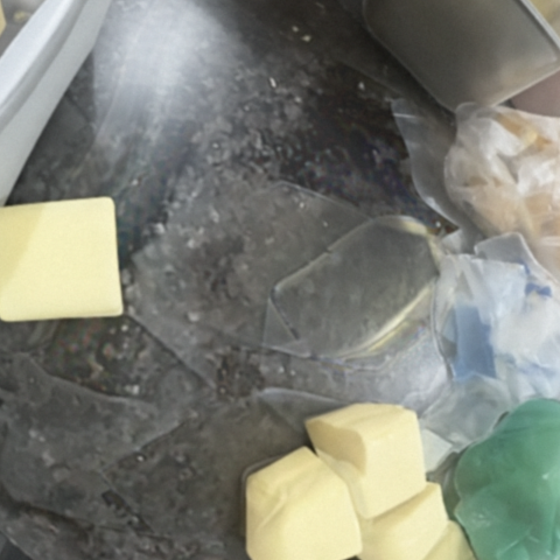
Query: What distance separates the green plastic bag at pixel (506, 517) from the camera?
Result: 27.4 cm.
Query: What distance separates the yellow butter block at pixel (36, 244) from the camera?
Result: 18.8 cm.
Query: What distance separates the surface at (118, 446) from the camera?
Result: 26.6 cm.
